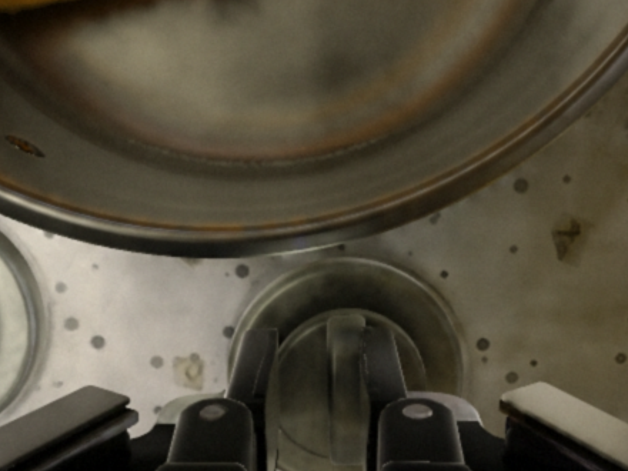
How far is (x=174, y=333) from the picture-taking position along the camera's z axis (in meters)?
0.185

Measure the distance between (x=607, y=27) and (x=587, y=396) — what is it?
10.9 centimetres

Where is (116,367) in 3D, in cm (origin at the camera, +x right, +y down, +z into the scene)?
(-4.5, 3.0, 18.7)

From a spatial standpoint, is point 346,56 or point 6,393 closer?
point 346,56

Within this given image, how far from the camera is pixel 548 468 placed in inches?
4.44

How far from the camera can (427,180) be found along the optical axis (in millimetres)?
98

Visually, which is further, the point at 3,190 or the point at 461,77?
the point at 461,77

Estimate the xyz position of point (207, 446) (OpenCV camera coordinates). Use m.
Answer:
(-0.015, 0.030, 0.117)

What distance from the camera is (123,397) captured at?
4.86 inches

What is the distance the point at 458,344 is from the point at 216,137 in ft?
0.234

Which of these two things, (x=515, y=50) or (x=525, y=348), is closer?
(x=515, y=50)

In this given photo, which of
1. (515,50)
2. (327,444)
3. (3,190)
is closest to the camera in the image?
(3,190)

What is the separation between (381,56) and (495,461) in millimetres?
77

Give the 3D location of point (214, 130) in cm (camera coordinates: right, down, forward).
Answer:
(-1.9, -2.0, 15.6)

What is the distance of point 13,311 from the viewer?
18.0 centimetres

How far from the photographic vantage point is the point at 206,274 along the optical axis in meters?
0.183

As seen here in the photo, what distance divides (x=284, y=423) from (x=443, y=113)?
0.247 feet

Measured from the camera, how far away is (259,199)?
0.121 metres

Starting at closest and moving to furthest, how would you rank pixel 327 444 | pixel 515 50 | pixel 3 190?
pixel 3 190 < pixel 515 50 < pixel 327 444

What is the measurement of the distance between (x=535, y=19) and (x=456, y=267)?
0.061 metres

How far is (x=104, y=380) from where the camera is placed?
0.187 m

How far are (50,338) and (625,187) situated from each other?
0.133 meters

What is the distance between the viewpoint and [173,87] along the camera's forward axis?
0.511 ft
